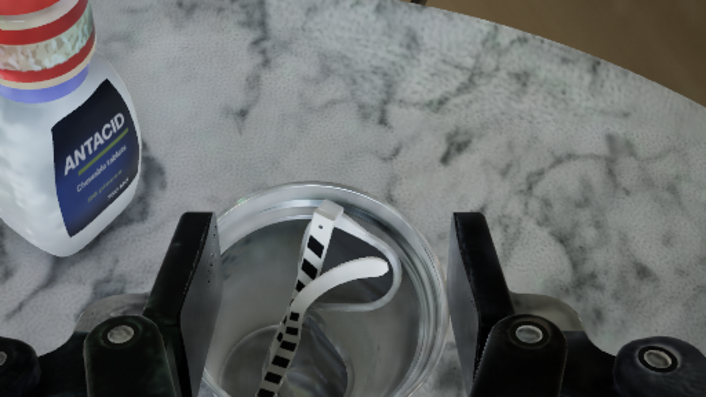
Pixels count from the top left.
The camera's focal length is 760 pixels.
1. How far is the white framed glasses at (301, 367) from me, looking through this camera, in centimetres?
Measured from the camera, the white framed glasses at (301, 367) is 35.3 centimeters away.
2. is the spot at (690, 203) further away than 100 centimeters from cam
Nope.
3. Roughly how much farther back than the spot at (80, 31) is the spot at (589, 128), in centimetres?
From the viewpoint, the spot at (589, 128) is farther than the spot at (80, 31) by approximately 22.7 centimeters.
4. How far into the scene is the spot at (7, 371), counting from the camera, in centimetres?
The spot at (7, 371) sits 11.3 centimeters from the camera.
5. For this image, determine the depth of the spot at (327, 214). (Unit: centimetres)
The range from the camera to the spot at (327, 214) is 28.7 centimeters.
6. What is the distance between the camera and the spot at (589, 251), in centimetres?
Relative to the camera, the spot at (589, 251) sits at a depth of 44.4 centimeters.
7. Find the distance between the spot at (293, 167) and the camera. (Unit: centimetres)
The distance from the camera to the spot at (293, 167) is 43.6 centimeters.
